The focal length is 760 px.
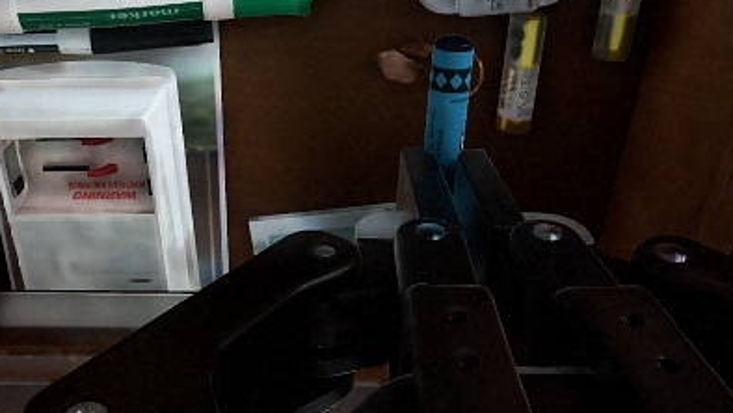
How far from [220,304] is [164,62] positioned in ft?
0.706

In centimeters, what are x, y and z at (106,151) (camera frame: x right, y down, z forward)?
(-10.1, -2.1, 28.9)

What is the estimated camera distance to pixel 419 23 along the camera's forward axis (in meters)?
0.307

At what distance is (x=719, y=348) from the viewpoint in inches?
5.10

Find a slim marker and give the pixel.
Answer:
(64, 38)

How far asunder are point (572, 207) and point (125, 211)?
0.200 m

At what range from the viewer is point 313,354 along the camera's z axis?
12.5cm

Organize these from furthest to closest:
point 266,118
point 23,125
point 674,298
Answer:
point 266,118
point 23,125
point 674,298

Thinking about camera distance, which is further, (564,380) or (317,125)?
(317,125)

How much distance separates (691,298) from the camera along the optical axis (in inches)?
4.76

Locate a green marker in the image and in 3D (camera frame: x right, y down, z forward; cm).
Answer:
(30, 12), at (-12.2, -7.0, 26.5)

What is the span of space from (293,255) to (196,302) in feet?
0.062

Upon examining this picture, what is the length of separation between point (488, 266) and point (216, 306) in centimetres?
5.6

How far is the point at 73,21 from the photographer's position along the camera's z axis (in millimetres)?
270

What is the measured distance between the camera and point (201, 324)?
0.102m

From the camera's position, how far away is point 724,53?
268 mm

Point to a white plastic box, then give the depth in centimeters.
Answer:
[56, 157], 28.9 centimeters

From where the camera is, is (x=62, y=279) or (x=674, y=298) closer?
(x=674, y=298)

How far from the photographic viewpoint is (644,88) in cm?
32.5

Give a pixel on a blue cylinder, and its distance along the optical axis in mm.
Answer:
(451, 60), 155 mm

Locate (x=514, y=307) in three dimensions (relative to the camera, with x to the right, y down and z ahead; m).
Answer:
(0.025, 0.017, 0.133)
